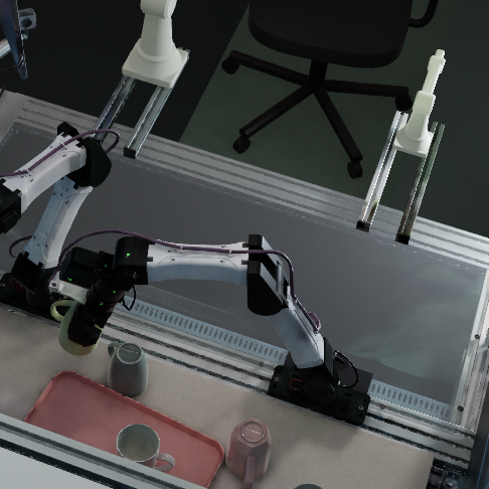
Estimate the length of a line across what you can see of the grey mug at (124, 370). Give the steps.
Physical span ≈ 7.7 cm
Edge pixels: (108, 370), (147, 370)
Span in the image = 147 - 108 = 39 px
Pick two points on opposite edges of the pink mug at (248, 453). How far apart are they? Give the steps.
Physical span ≈ 8.0 cm
Edge pixels: (227, 449), (269, 457)
Span in the image = √((269 - 227)² + (457 - 449)²) = 43 px
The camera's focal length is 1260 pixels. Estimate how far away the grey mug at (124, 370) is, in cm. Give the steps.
Depth = focal length × physical span / span in the image = 1260 × 7.7 / 39 = 248.8 cm
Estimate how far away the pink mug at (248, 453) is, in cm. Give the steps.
Depth = focal length × physical span / span in the image = 1260 × 8.0 / 43 = 234.4 cm
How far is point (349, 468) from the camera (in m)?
2.436
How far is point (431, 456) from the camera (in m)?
2.463
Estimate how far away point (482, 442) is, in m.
2.337
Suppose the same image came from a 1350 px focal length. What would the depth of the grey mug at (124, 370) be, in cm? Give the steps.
Depth = focal length × physical span / span in the image = 1350 × 7.7 / 39 = 266.5 cm
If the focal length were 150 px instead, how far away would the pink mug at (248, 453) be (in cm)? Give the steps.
Depth = focal length × physical span / span in the image = 150 × 8.0 / 43 = 27.9 cm
